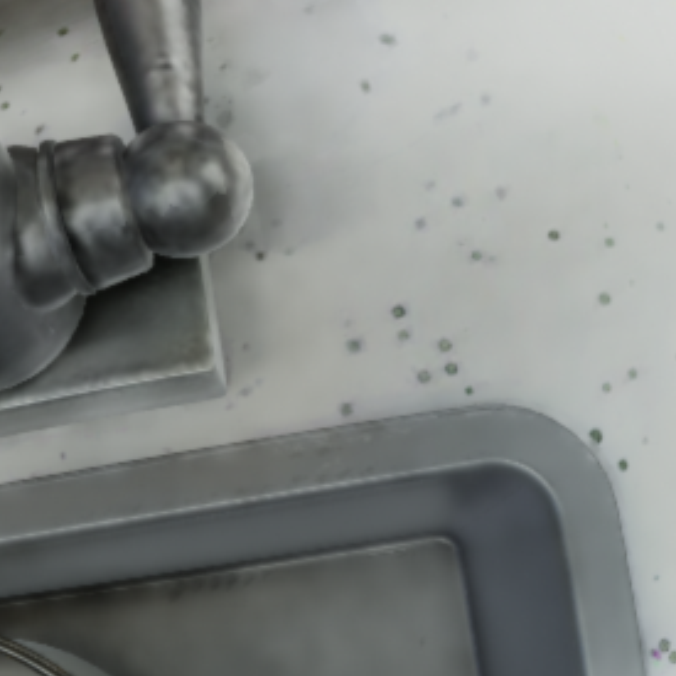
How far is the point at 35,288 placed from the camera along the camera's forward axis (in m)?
0.13

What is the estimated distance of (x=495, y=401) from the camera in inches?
6.80

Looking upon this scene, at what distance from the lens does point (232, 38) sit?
0.20m

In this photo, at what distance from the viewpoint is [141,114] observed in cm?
13.8

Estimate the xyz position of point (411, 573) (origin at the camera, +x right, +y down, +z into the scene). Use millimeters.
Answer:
(22, 69, 224)

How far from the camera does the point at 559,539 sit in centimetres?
16.3

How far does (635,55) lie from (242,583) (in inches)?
7.48

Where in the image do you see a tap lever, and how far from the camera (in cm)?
(183, 188), 12.9 cm

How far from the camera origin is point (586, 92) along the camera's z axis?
0.20m

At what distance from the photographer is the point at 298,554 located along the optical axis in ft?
0.73

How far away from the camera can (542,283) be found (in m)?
0.18

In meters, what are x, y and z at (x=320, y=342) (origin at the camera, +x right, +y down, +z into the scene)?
(-0.004, 0.001, 0.176)
